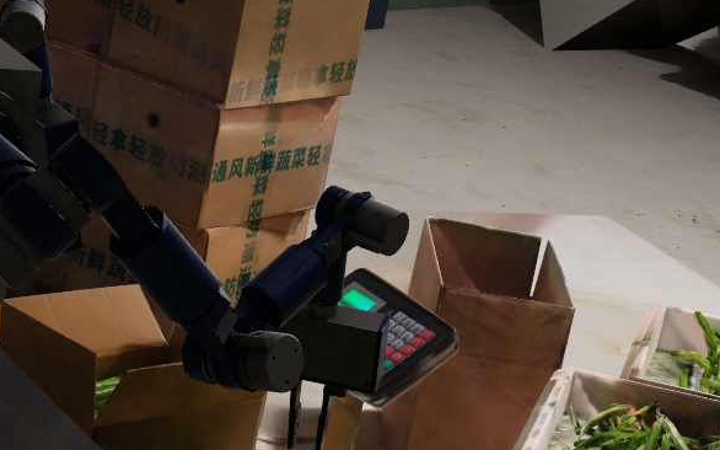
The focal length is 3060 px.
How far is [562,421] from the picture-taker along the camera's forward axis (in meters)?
4.328

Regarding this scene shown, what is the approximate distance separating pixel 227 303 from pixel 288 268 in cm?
17.6

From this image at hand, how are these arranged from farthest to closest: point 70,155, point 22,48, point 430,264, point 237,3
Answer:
point 430,264 > point 237,3 > point 22,48 > point 70,155

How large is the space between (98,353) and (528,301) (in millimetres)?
777

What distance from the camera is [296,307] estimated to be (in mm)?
3337

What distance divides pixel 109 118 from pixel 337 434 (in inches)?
24.18

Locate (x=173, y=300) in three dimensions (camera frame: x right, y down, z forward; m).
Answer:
(-0.190, 0.077, 3.129)

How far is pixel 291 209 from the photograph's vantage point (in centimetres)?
445.8

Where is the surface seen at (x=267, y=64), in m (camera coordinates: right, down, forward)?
(-0.129, -0.224, 4.272)

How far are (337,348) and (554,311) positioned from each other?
3.098ft

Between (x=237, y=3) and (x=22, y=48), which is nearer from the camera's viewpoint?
(x=22, y=48)

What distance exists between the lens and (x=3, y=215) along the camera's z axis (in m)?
3.008

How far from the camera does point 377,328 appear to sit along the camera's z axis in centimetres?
350.4

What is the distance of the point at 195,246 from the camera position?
4304mm

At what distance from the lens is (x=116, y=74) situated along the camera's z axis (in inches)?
171.07

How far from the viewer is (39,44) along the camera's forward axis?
381.3 centimetres
